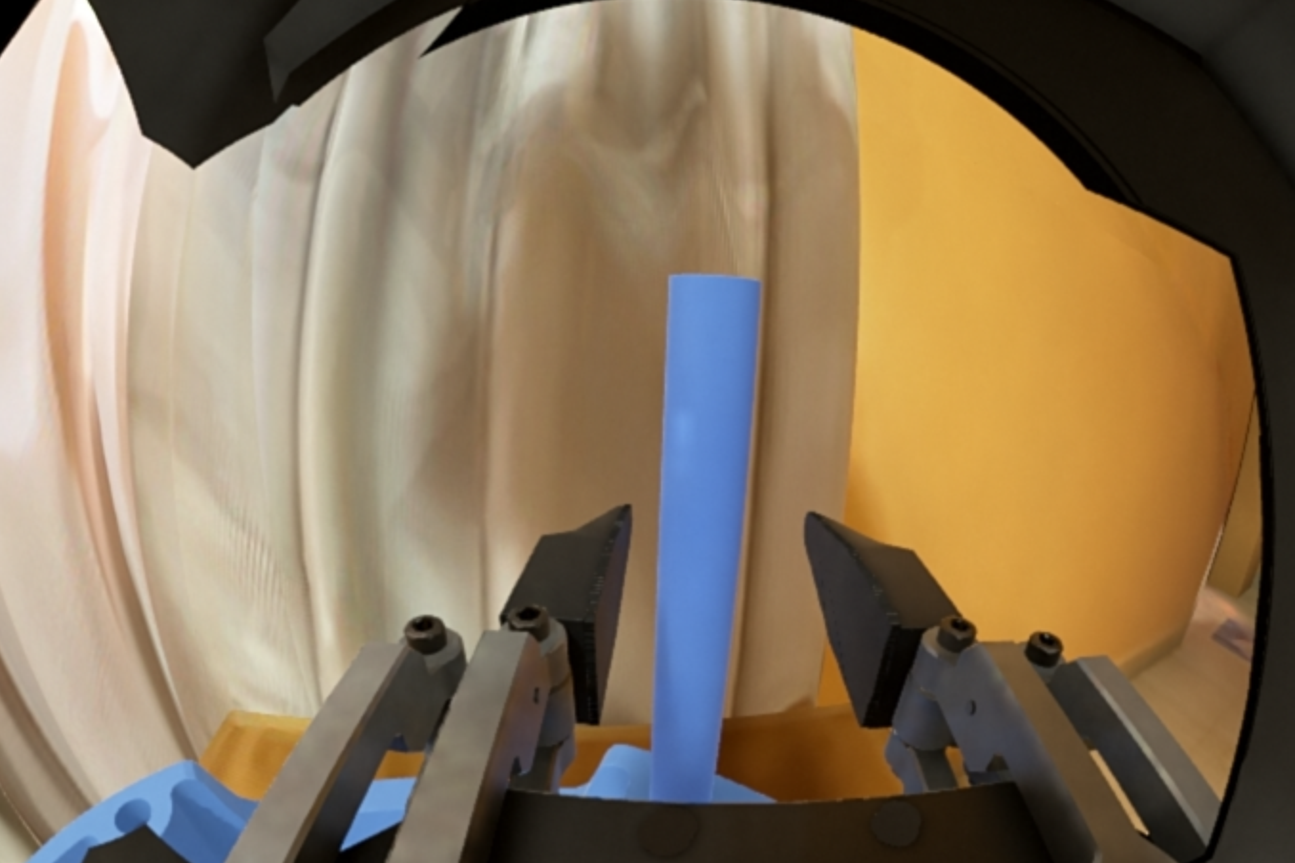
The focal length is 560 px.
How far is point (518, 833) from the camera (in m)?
0.040
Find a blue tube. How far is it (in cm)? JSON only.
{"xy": [700, 464], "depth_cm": 12.5}
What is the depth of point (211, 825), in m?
0.147
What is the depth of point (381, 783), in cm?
20.8
